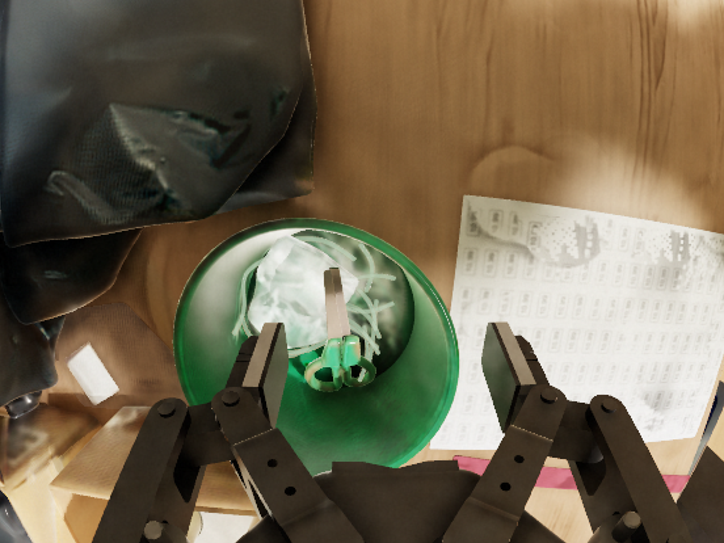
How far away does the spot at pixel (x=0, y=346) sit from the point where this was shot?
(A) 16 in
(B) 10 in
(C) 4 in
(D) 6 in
B
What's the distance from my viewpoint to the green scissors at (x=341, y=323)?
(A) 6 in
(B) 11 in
B
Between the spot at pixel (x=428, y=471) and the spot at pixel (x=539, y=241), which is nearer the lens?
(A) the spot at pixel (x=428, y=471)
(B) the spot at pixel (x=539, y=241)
A
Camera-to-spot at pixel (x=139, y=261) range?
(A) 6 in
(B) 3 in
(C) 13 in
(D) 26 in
C
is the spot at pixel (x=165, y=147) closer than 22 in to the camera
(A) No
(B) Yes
B
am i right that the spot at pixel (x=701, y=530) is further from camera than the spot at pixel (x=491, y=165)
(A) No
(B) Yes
B
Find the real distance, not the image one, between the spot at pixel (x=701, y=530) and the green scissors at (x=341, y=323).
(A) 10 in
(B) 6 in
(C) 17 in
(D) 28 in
D
